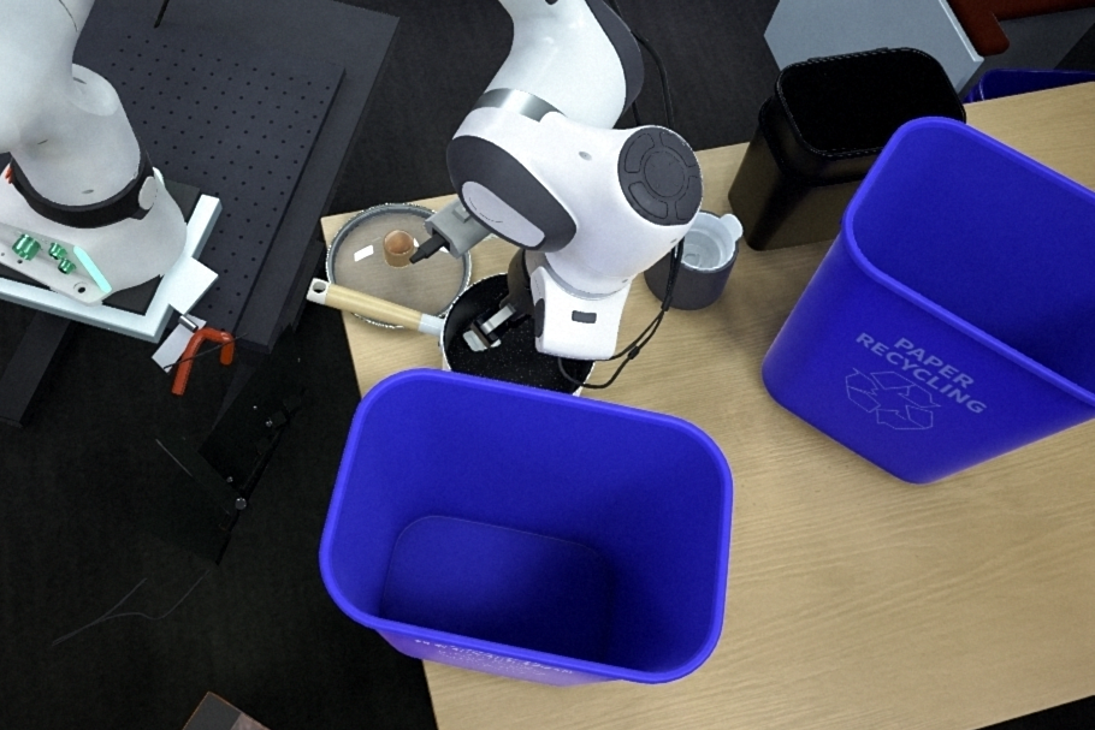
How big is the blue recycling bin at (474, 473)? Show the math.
Actual span ≈ 29.1 cm
Edge pixels: (332, 494), (727, 573)
Apparent span = √((727 - 332)² + (573 - 494)²) = 403 px
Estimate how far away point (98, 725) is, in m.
1.551
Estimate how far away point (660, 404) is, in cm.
105.1
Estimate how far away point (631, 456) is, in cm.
77.1
